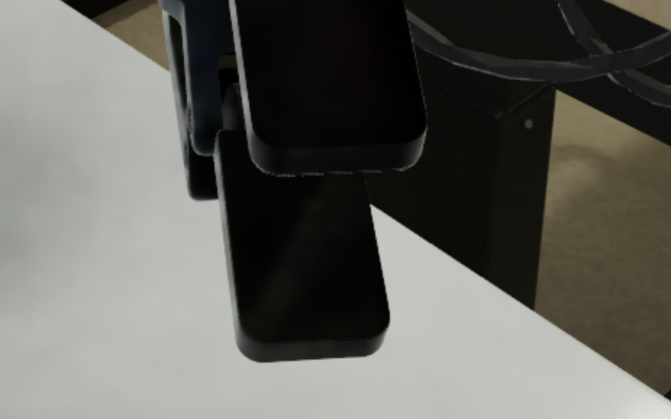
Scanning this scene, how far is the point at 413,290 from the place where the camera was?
1.982ft

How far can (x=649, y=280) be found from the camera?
1753mm

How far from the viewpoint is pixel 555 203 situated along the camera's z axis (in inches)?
72.21

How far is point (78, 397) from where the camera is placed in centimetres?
56.2

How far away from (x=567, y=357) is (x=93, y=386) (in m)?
0.142

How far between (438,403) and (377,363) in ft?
0.079

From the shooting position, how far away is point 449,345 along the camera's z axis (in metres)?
0.585

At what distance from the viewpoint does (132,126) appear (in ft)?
2.181

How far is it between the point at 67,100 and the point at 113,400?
151 mm

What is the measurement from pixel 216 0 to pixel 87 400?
0.924 ft

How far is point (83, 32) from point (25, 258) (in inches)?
5.08

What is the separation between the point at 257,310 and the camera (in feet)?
0.892

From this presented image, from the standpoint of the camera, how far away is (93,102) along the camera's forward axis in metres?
0.675

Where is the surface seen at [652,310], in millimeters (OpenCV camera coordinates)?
(282, 90, 1721)

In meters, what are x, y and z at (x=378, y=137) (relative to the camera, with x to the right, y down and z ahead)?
(0.005, -0.009, 0.233)

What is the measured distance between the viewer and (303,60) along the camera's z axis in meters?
0.238

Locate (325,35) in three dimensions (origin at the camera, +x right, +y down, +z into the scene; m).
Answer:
(-0.001, -0.022, 0.240)
